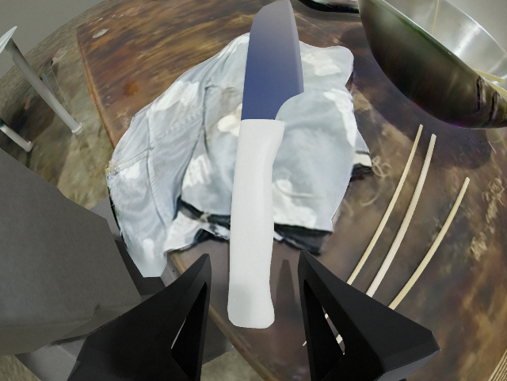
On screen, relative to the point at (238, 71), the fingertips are lower.
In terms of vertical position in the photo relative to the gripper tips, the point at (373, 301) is further down.
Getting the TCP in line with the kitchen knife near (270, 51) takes 1.3 centimetres right and 11.0 centimetres up.
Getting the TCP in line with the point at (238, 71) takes 1.2 centimetres left and 9.4 centimetres up.
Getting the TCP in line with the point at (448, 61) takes 13.1 centimetres right and 11.9 centimetres up.
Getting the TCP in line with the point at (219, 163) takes 2.0 centimetres left and 3.8 centimetres up.
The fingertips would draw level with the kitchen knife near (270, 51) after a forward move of 9.1 centimetres.
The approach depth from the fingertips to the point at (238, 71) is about 9.8 centimetres.
